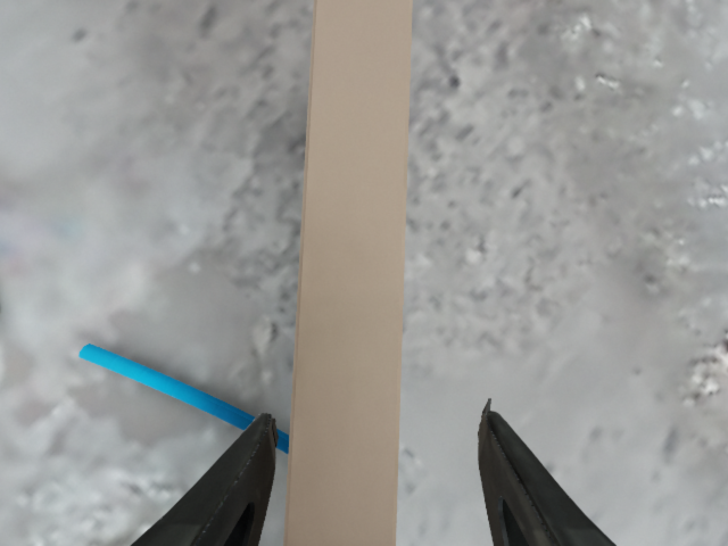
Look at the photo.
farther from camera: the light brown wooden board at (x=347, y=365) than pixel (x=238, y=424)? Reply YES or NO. NO
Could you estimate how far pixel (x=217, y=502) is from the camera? 66 mm
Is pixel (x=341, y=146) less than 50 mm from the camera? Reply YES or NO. NO
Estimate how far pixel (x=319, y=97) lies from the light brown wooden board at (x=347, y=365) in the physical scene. 52 mm
